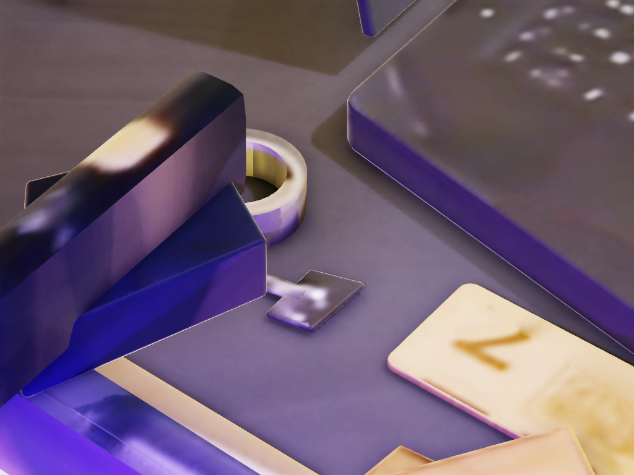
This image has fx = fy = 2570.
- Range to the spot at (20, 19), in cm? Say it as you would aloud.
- Ninety-nine centimetres
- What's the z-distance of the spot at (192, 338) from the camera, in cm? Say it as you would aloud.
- Eighty-five centimetres
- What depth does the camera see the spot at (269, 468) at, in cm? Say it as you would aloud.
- Seventy-eight centimetres
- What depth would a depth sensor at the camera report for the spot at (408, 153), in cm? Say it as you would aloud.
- Ninety centimetres
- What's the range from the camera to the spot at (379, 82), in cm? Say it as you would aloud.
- Ninety-two centimetres
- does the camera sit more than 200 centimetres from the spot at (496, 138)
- No
